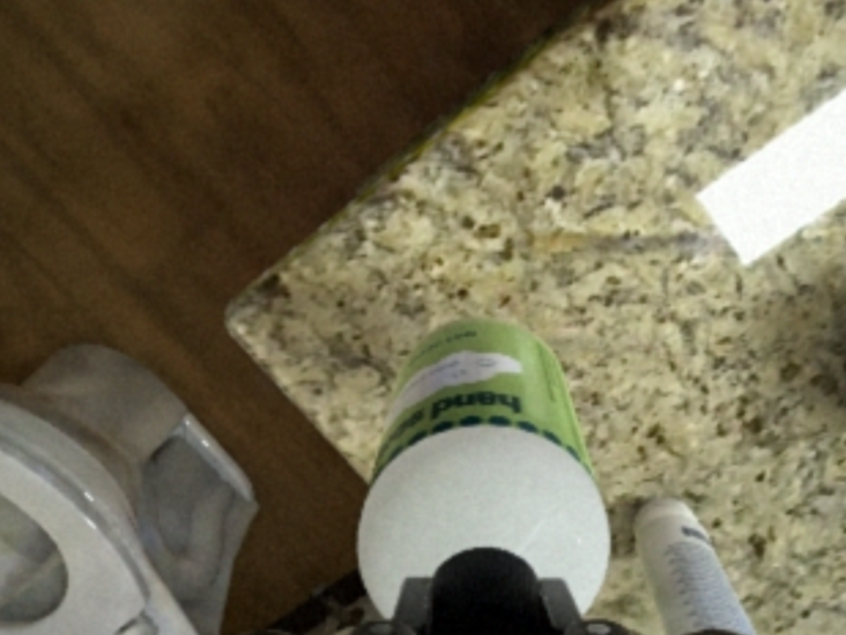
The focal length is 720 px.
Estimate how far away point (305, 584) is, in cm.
144.1
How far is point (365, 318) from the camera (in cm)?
37.3
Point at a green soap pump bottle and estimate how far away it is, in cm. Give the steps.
Pixel: (458, 395)
Edge pixels: (375, 467), (591, 464)
Span in pixels = √((591 − 375)² + (467 − 464)²) = 216 px
True span ≈ 5.8 cm
Depth = focal length × true span / span in pixels = 720 × 5.8 / 216 = 19.3 cm
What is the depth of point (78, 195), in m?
1.16
